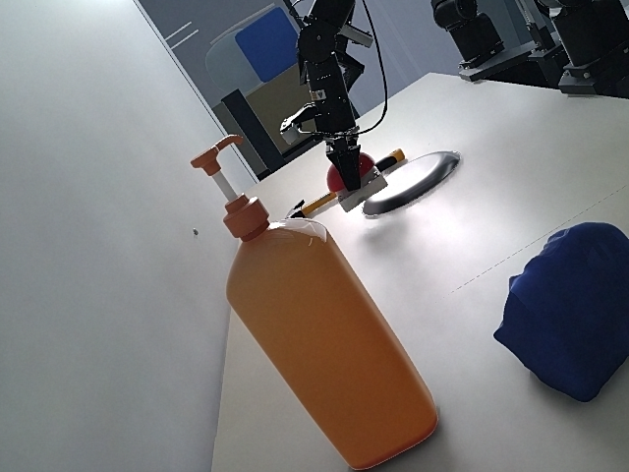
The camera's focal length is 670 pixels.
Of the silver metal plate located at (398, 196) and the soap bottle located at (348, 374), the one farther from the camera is the silver metal plate.
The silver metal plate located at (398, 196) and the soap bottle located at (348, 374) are 627mm apart.
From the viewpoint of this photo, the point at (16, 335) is 537mm away.
